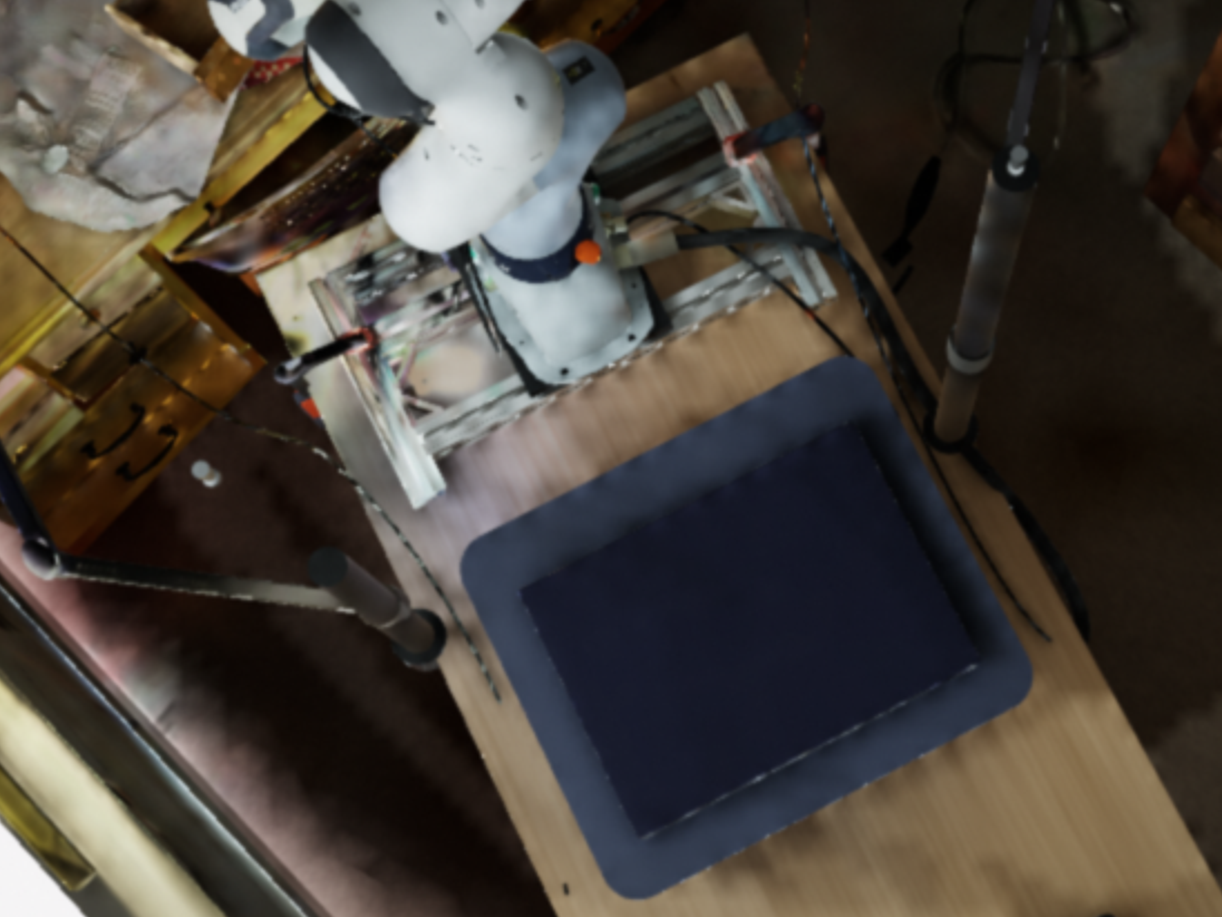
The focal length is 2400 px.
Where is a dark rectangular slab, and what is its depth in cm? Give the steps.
Pixel: (815, 619)
Opposite edges: (577, 716), (916, 541)
Size in the image = sqrt((916 - 577)^2 + (716 - 541)^2) = 382 px
Actual size: about 35.8 cm
Depth = focal length * actual size / size in the image = 2400 * 35.8 / 382 = 224.9 cm
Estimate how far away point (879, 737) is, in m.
2.266
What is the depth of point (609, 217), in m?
2.510
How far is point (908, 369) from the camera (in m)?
2.559
